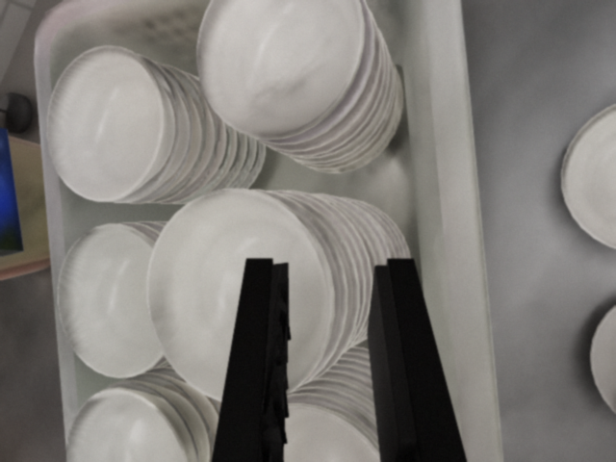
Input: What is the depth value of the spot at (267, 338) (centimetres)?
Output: 10.9cm.
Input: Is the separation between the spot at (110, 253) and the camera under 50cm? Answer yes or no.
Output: Yes.
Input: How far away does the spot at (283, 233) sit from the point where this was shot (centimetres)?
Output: 19.1cm.
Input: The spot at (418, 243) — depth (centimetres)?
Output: 31.2cm.
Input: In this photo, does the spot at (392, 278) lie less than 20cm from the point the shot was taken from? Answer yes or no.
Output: Yes.
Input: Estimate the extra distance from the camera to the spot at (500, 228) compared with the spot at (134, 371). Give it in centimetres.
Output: 4.9cm.
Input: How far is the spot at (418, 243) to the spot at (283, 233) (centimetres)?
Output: 14.2cm.
